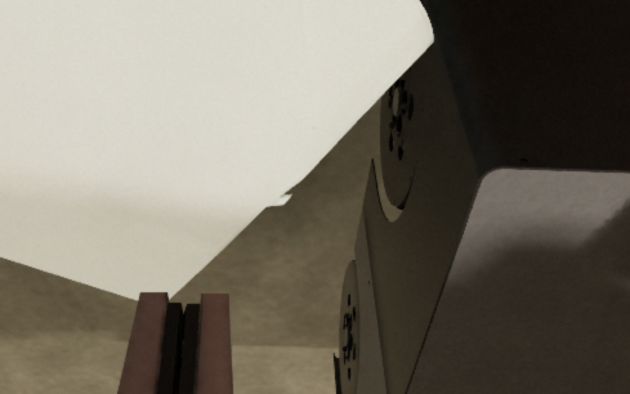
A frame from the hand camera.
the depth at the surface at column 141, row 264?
Approx. 50.6 cm

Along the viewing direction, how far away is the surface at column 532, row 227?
Approx. 43.6 cm

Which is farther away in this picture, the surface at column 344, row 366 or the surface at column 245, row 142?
The surface at column 344, row 366

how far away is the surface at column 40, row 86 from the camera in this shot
Approx. 40.1 cm

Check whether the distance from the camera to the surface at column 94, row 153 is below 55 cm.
Yes

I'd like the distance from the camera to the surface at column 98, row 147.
Approx. 43.1 cm

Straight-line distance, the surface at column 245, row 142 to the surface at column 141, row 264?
Approx. 13.8 cm

